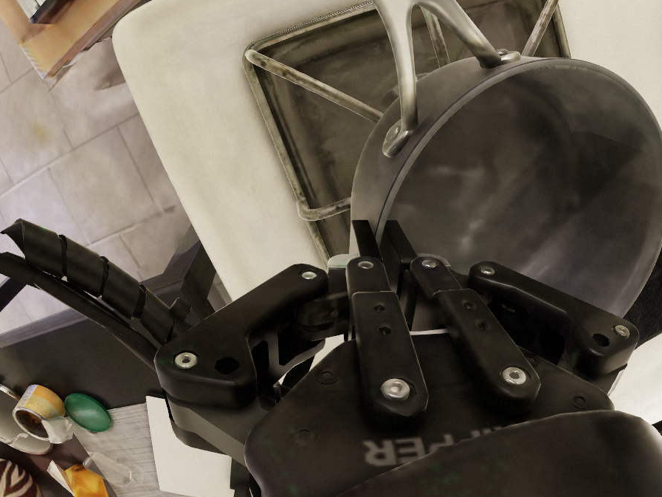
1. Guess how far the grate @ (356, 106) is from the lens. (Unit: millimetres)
~216 millimeters
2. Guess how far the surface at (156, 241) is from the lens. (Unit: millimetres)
~1258 millimeters
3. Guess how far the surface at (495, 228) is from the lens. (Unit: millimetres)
~253 millimeters
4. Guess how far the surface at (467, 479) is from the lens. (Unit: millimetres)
~40 millimeters
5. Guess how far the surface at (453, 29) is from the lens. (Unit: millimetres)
~124 millimeters
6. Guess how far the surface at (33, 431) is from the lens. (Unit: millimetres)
~547 millimeters
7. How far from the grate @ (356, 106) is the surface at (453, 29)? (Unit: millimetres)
~96 millimeters
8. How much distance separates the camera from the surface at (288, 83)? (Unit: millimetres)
~257 millimeters
